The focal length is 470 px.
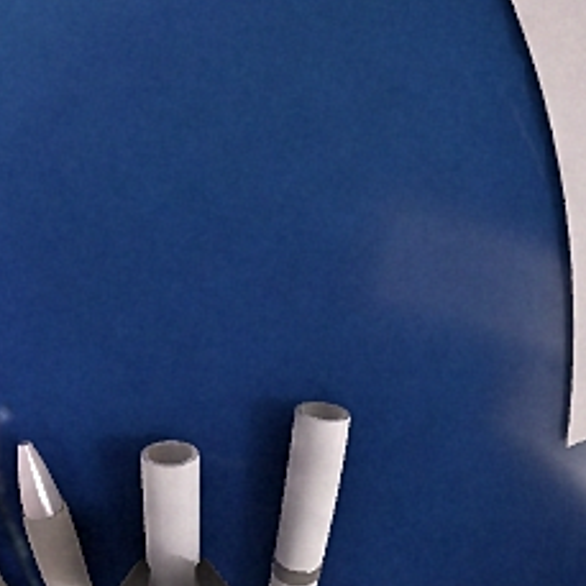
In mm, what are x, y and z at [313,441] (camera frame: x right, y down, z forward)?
(5, 29, 90)

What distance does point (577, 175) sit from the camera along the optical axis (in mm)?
109

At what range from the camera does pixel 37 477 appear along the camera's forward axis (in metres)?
0.079

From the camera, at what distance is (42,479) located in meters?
0.079

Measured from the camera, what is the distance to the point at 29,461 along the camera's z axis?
0.257 feet

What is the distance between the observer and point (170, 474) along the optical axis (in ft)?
0.262

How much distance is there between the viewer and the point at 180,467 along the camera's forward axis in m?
0.080

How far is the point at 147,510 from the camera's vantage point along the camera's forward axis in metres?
0.082

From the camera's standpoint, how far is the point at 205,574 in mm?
82

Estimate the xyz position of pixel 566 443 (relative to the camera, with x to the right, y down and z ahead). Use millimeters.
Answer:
(83, 36, 120)

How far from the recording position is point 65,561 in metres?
0.080
